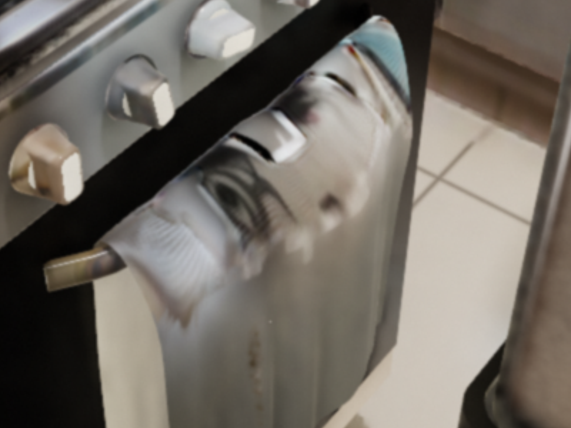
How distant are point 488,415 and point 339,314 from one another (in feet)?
1.360

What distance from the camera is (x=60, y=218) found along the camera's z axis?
68.4cm

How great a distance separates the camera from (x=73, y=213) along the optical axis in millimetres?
691

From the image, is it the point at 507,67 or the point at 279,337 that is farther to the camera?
the point at 507,67

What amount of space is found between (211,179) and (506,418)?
312 mm

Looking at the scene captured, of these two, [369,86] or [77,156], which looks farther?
[369,86]

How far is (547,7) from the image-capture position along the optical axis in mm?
1530

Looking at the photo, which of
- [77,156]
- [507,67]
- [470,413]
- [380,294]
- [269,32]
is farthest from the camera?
[507,67]

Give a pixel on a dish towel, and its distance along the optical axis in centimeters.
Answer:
(239, 261), 75.0 centimeters

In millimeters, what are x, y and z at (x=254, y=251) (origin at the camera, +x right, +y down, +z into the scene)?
(-18, 22, 753)

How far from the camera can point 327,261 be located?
32.19 inches

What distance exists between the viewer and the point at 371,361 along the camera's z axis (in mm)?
1207

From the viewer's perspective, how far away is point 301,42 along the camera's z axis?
0.814 meters

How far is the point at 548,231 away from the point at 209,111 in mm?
396

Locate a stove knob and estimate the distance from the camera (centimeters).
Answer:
(36,156), 60.3 centimeters

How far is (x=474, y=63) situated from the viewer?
1.736 m

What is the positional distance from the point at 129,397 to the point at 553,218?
1.626ft

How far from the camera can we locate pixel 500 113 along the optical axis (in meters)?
1.759

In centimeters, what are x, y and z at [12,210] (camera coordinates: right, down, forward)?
(-13.3, -0.2, 63.4)
